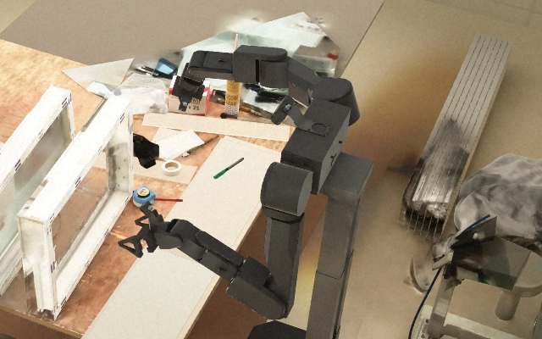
The long flat beige strip at column 205, row 126 vs pixel column 49, row 97: is the first one farther from the camera?
A) Yes
B) No
-> A
I'm wondering how far the grey triangular pane at column 102, row 73 is from the long flat beige strip at column 205, row 126.
A) 0.3 meters
B) 0.2 meters
C) 0.5 meters
-> C
What distance is the beige rectangular sheet at column 189, row 171 from the camera at?
A) 3.4 meters
B) 1.9 meters
C) 1.1 meters
-> A
Between the beige rectangular sheet at column 189, row 171 and the blue tape measure at column 139, row 197, what's the distance?
A) 0.2 meters
B) 0.4 meters
-> A
Tell me: the blue tape measure at column 139, row 197 or the grey triangular pane at column 102, row 73, which is nearer the camera?
A) the grey triangular pane
B) the blue tape measure
-> B
From the camera's point of view, is pixel column 352, row 176 or pixel column 181, row 159 farther away?
A) pixel column 352, row 176
B) pixel column 181, row 159
-> B
